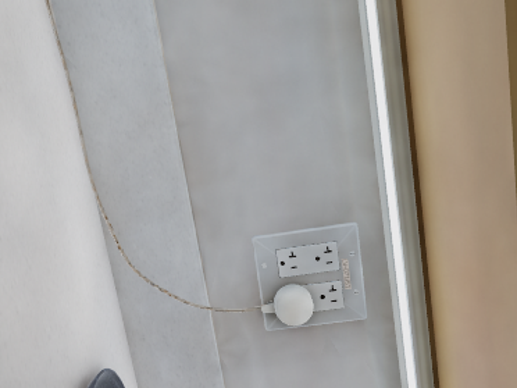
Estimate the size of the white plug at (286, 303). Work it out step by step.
Physical size ≈ 4.5 cm
Edges: (276, 292), (304, 322)
Size in pixels = sqrt((304 - 276)^2 + (322 - 292)^2) = 41 px
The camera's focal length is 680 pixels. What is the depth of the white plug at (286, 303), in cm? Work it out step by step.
Distance from the camera = focal length * physical size / size in pixels = 680 * 4.5 / 41 = 74.6 cm
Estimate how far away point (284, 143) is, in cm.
73.3
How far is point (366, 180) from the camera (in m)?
0.735
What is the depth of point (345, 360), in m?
0.795
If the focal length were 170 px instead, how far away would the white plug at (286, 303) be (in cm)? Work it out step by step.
Distance from the camera = focal length * physical size / size in pixels = 170 * 4.5 / 41 = 18.7 cm
